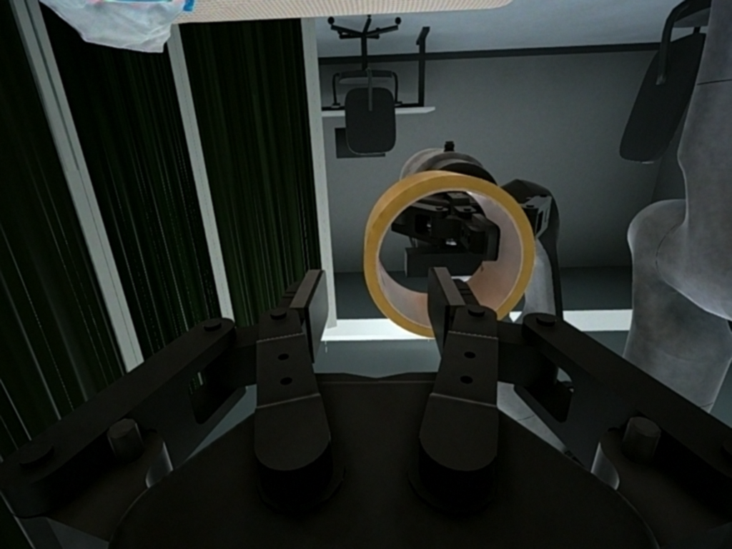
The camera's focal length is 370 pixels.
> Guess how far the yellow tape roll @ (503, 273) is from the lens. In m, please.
0.205 m
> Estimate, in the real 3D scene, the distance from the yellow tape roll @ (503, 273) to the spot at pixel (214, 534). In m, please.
0.185 m
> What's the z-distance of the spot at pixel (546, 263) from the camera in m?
0.467 m
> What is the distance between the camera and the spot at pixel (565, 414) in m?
0.098 m
